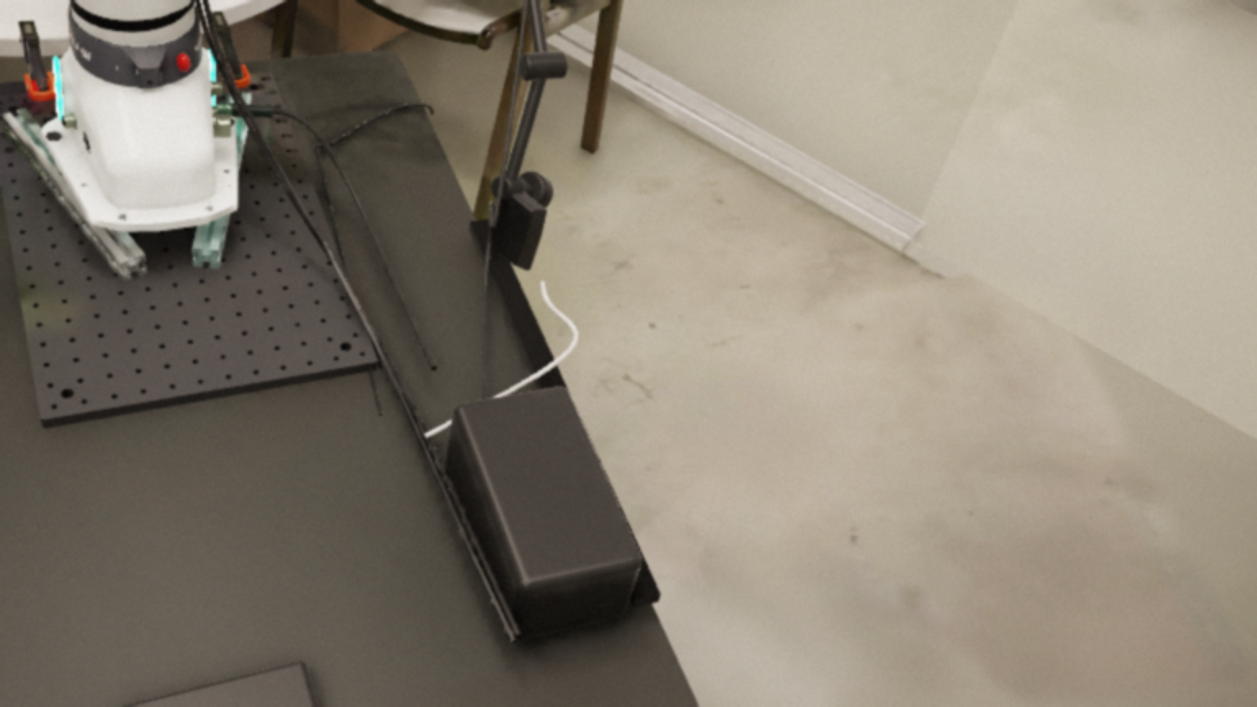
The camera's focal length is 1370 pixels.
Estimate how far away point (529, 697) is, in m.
1.129
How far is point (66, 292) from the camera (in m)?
1.307
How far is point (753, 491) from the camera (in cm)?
228.4
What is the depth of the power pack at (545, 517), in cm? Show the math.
Physical span ≈ 21.4 cm
Edges: (496, 397), (589, 623)
Span in pixels = √((589 − 496)² + (623 − 397)²) = 244 px
Depth = focal length × physical span / span in pixels = 1370 × 21.4 / 244 = 120.2 cm
